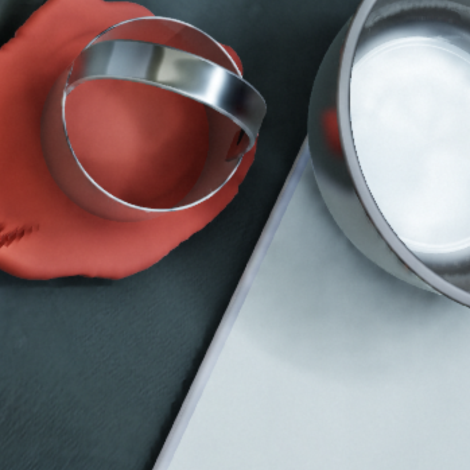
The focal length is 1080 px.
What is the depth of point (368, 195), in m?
0.307
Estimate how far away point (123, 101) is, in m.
0.336
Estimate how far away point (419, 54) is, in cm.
38.2
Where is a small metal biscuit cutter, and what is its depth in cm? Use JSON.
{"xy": [158, 55], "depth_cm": 26.6}
